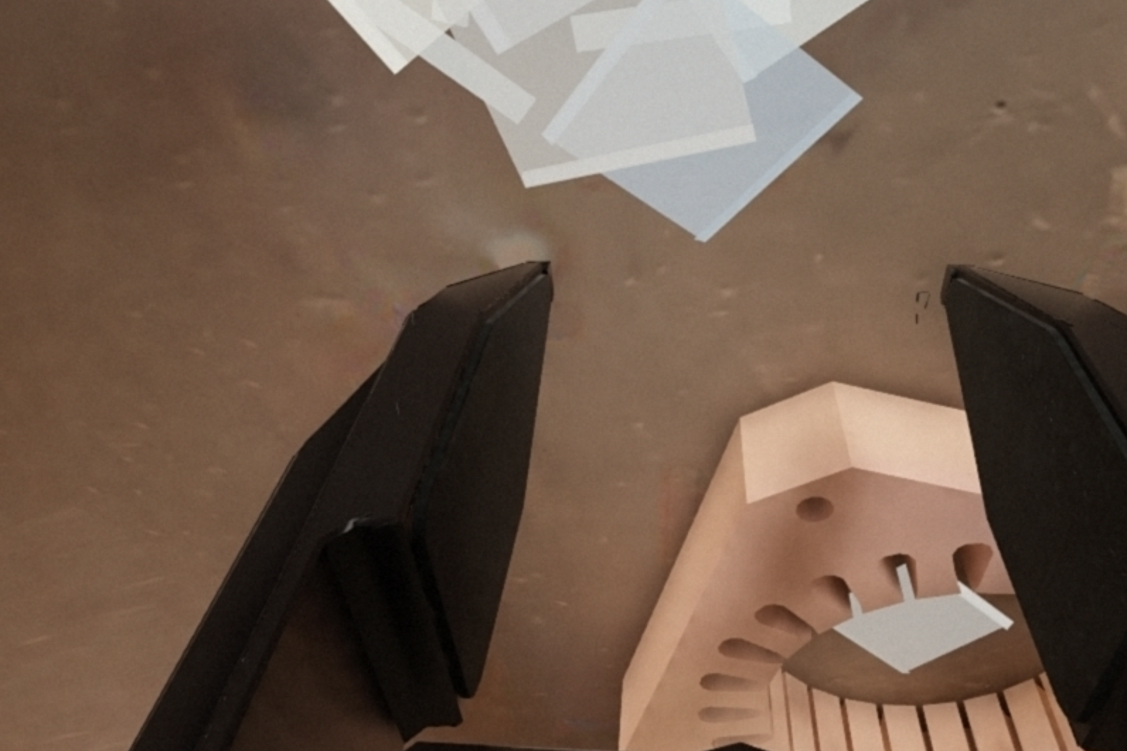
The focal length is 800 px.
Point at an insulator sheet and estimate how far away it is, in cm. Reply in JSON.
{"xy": [632, 71], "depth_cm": 10.9}
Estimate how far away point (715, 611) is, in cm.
16.1
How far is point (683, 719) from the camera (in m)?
0.185
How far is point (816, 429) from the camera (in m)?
0.147
